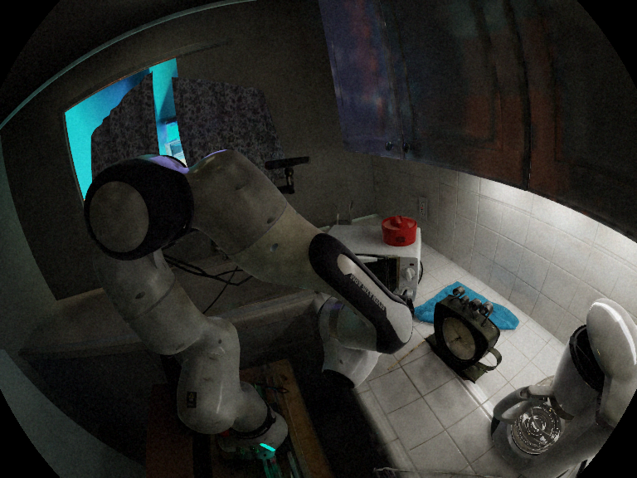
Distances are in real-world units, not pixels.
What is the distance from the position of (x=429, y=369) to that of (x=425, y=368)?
13 millimetres

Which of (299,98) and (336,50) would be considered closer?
(336,50)

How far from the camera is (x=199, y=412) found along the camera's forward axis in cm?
26.4

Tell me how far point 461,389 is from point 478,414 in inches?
3.44

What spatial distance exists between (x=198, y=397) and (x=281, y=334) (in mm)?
678

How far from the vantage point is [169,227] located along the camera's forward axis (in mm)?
201

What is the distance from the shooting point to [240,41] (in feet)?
3.138

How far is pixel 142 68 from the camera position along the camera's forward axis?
2.724 ft

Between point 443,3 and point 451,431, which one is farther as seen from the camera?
point 451,431

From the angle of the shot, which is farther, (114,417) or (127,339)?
(114,417)

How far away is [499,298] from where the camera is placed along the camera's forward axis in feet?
2.268

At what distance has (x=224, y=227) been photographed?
259mm

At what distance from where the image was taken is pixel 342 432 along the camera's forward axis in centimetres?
111.1

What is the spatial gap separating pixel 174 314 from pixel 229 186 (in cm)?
19.6

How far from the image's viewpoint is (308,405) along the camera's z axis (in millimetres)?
1320

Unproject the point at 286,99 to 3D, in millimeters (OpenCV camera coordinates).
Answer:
(-174, -760, 1162)

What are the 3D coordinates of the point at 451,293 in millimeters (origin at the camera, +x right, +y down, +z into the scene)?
(483, 197, 774)
